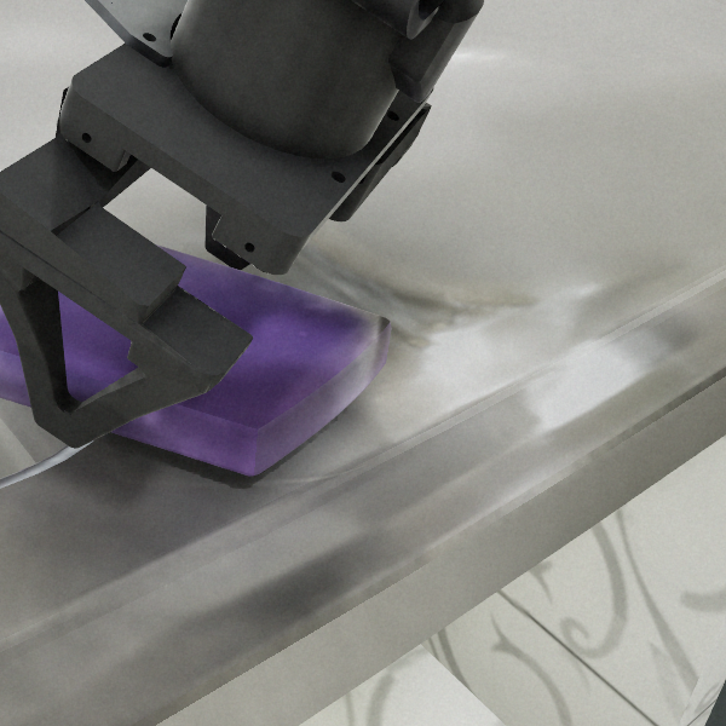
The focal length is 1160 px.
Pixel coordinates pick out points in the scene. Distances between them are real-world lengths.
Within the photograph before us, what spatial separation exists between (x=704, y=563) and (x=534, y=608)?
0.251m

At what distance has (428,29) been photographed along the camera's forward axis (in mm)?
258

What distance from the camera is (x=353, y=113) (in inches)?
10.87

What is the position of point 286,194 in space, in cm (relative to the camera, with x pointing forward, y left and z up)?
(26.8, 1.8, 3.9)

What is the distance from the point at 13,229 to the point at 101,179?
26 millimetres

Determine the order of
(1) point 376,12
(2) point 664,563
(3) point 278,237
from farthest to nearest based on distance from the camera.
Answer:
(2) point 664,563
(3) point 278,237
(1) point 376,12

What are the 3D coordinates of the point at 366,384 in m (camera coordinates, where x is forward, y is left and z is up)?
(0.369, -0.001, -0.007)

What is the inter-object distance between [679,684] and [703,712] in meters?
0.091

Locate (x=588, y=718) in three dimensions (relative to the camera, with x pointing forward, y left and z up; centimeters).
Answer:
(123.9, -23.6, -37.1)

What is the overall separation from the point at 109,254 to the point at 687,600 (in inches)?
36.06

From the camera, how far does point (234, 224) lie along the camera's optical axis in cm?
26.3

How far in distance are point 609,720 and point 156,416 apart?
1.000 meters

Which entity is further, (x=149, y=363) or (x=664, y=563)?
(x=664, y=563)

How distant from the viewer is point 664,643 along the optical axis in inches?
43.85

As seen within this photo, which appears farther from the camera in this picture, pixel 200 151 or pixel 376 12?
pixel 200 151

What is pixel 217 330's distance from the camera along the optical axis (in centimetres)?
27.1

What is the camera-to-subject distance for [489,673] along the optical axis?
4.418 ft

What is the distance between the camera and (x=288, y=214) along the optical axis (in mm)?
264

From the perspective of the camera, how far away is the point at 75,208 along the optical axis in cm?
26.4

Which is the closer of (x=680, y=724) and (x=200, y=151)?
(x=200, y=151)

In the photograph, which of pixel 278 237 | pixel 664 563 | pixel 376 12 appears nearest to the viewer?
pixel 376 12

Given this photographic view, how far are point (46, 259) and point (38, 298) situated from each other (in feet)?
0.091

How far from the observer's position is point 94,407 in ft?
0.992
